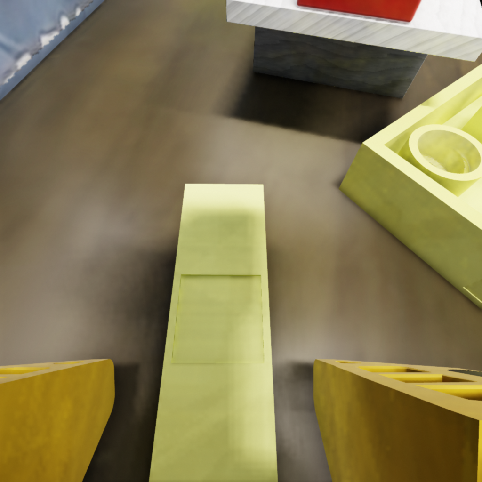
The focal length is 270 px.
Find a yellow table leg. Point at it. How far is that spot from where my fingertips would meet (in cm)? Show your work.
Where the fingertips would meet: at (214, 375), depth ≈ 8.1 cm
Yellow table leg: at (227, 322), depth ≈ 8.1 cm
Ahead = object depth - fingertip depth = 8.1 - 8.1 = 0.0 cm
Right of the fingertips ≈ 0.4 cm
Down from the fingertips ≈ -1.6 cm
Total distance = √(ahead² + right² + down²) = √(0.0² + 0.4² + (-1.6)²) = 1.6 cm
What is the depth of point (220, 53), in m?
0.199
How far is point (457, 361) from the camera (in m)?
0.104
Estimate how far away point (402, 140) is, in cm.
12.9
